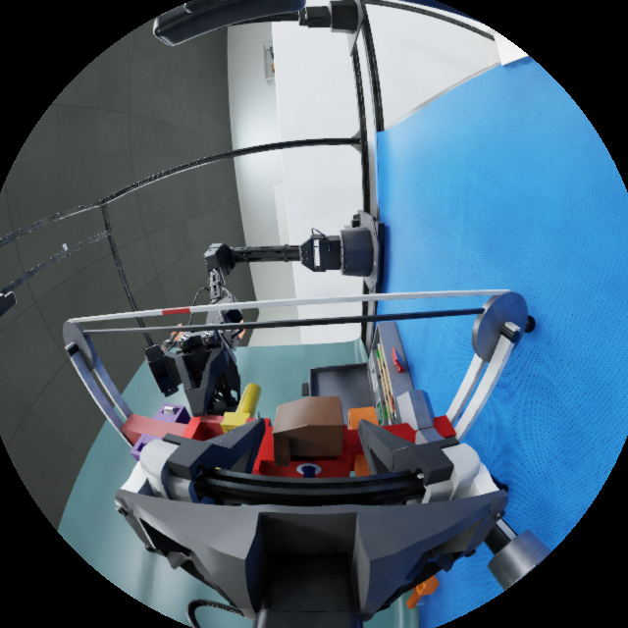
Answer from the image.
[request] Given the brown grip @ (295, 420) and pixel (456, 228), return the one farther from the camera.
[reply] pixel (456, 228)
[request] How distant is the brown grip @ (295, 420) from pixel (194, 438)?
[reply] about 105 mm
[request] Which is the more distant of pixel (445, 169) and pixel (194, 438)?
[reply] pixel (445, 169)
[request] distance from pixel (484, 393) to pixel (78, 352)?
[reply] about 346 mm
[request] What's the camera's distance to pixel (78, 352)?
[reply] about 134 mm
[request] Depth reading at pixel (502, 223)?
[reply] about 146 mm
